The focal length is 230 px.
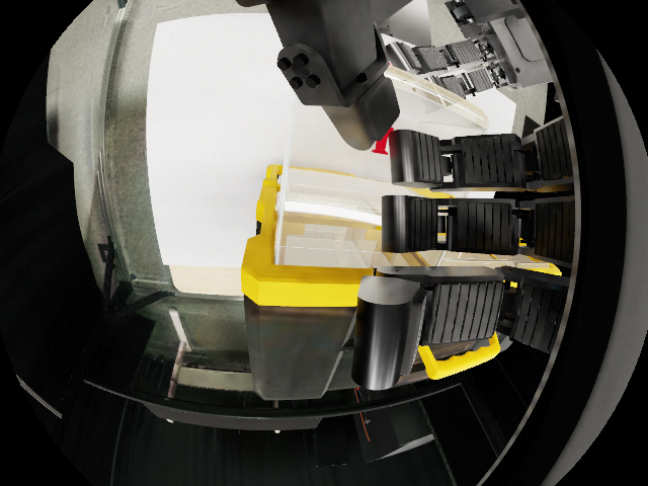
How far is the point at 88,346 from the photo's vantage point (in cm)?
65.7

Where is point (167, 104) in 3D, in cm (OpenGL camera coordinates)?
(-26.7, 23.6, -28.0)

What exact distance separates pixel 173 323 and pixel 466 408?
7.216 feet

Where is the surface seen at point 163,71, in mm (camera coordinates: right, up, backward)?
(-272, 291, -247)

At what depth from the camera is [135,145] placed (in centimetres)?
86.1

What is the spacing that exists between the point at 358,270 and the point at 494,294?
0.257ft

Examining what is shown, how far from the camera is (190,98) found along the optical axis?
0.287 metres

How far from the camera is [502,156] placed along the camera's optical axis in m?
0.074

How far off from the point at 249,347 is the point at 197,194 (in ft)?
1.084

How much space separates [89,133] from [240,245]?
1.380 meters

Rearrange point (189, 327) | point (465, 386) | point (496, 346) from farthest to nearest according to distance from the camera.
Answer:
point (189, 327) → point (465, 386) → point (496, 346)

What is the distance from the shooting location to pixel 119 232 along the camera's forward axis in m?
1.067

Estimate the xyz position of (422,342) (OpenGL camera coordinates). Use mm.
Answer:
(33, -33, -68)

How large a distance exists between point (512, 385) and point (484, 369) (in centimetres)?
27.5

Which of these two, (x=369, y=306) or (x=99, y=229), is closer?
(x=369, y=306)

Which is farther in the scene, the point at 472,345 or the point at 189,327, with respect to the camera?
the point at 189,327

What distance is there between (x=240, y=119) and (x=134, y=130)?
3.497 feet

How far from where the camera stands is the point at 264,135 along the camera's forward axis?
1.140 feet

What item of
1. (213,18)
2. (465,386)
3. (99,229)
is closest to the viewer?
(213,18)

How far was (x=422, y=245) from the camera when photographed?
8.7 cm

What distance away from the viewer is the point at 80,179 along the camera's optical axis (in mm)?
828

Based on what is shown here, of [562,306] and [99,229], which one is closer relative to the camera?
[562,306]

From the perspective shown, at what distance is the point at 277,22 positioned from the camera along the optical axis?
0.040 m
